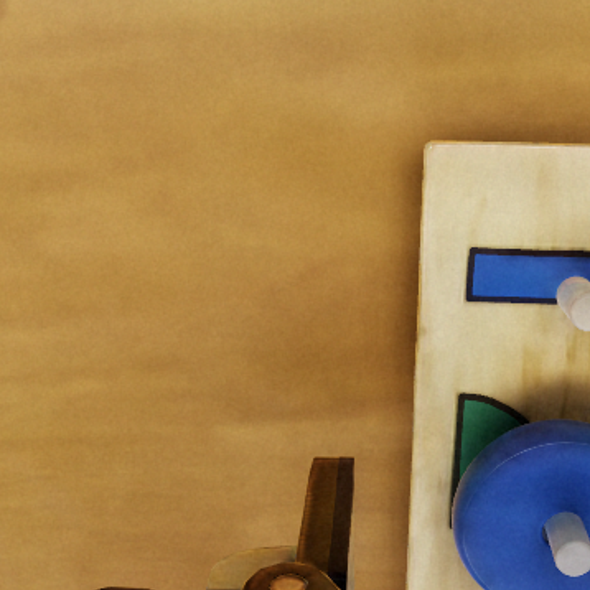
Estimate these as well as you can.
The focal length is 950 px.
1. What depth would a depth sensor at the camera report for the point at <173, 386>? In cm, please. Round it. Answer in JSON.
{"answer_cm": 19}
2. Which of these two is further from the camera: the point at <109, 389>, the point at <538, 215>? Answer in JSON.
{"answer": "point at <109, 389>"}
3. From the camera, how far is the point at <500, 218>? In cm, please. Round it. Answer in JSON.
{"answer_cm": 16}
4. Tell me how far it is between the point at <500, 218> and the point at <2, 220>. In cm, please. Round it. Answer in JSON.
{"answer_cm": 9}
5. Distance of the point at <491, 107> from the lens? In cm, please. Round it. Answer in JSON.
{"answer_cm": 17}
6. Give me the direct distance from the point at <491, 107> to the point at <538, 215>. In cm, please. Round it. Answer in JSON.
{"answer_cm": 2}
7. Estimate the true distance between the point at <173, 386> and the point at <23, 139>. In cm, please. Round it. Answer in JSON.
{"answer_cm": 5}
8. Let me know the depth of the point at <23, 139>. In cm, please. Round it. Answer in JSON.
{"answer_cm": 18}
